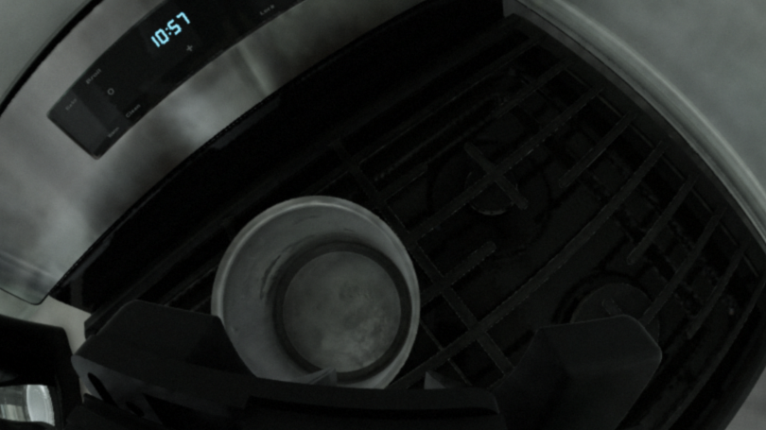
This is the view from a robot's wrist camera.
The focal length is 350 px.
How far is the gas stove at x=286, y=165 from the tool's pointing line, up or down, in the wrist camera image, in cm?
2.8 centimeters up.

In a straight line, how far is the spot at x=393, y=284 from the fingertips, in cm?
14.9 centimeters.

Compute the x-y correction (tool frame, no approach) needed to point the gripper at the spot at x=676, y=206. Answer in cm.
29.6 centimeters right / 2.0 centimeters up.

How far forward must the end effector still travel before its fingertips come level with the gas stove at x=286, y=165, in cm?
24.7 centimeters.

In this wrist-cam shot, is the gas stove at x=286, y=165 on the left or the right side of the fingers?
Left.

how far till the fingertips are even with the spot at x=676, y=206
Answer in cm.
14.3 centimeters.

